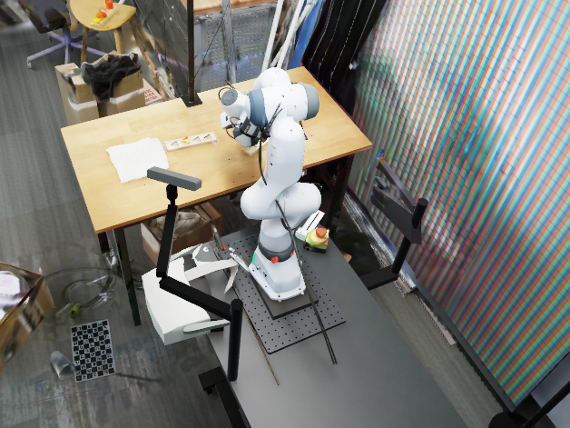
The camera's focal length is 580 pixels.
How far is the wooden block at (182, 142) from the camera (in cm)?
244.4
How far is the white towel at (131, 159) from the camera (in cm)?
237.6
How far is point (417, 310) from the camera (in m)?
2.87
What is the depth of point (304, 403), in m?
1.76
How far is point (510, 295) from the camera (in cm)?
225.3
